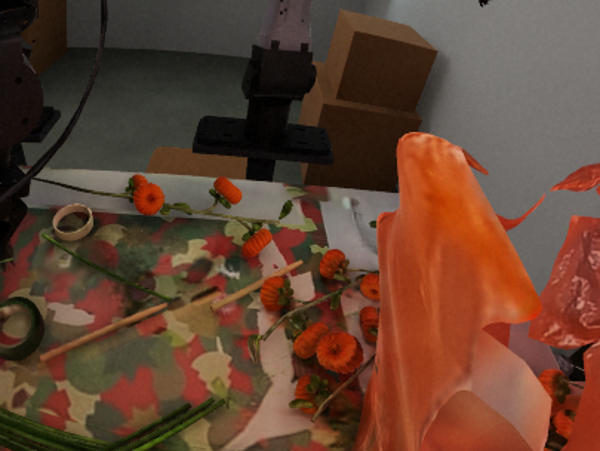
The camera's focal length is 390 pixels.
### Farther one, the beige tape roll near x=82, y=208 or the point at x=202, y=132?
the point at x=202, y=132

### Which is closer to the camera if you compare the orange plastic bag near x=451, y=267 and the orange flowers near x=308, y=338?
the orange plastic bag

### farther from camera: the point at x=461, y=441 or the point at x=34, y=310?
the point at x=34, y=310

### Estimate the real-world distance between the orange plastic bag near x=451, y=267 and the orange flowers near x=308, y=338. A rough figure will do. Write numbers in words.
eight inches

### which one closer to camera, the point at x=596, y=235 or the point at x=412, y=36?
the point at x=596, y=235

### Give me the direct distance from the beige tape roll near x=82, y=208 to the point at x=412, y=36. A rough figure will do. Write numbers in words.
sixty inches

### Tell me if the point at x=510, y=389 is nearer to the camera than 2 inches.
no

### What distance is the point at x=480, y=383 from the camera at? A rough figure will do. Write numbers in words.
four inches

